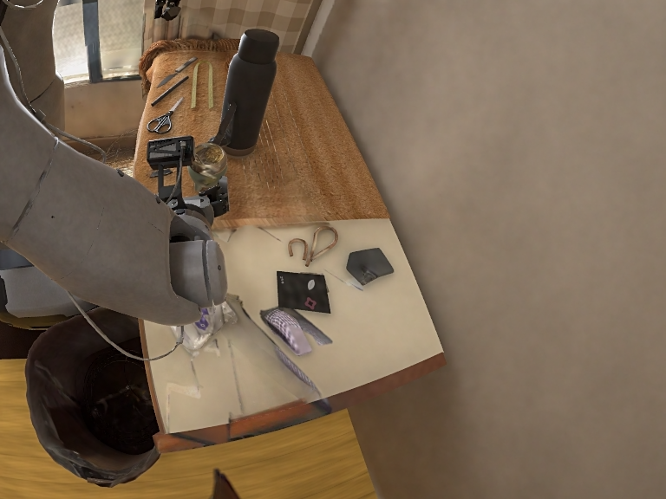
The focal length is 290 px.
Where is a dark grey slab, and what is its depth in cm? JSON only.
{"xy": [371, 264], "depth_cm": 63.6}
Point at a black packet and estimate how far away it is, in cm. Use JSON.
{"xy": [295, 286], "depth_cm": 55.4}
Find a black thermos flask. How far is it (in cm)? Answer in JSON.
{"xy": [251, 94], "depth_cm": 49.8}
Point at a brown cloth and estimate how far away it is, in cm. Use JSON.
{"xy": [318, 197], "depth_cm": 67.7}
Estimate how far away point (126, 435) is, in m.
0.769
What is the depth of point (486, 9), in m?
0.403
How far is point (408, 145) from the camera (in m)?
0.701
